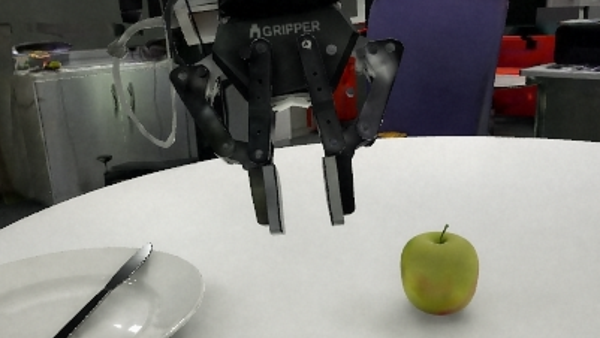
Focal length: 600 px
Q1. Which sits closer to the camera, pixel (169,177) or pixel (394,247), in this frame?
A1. The closer one is pixel (394,247).

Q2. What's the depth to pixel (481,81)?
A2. Depth: 186.1 centimetres.

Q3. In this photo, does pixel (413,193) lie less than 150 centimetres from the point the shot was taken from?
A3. Yes

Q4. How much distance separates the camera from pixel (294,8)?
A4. Looks like 33.9 centimetres.

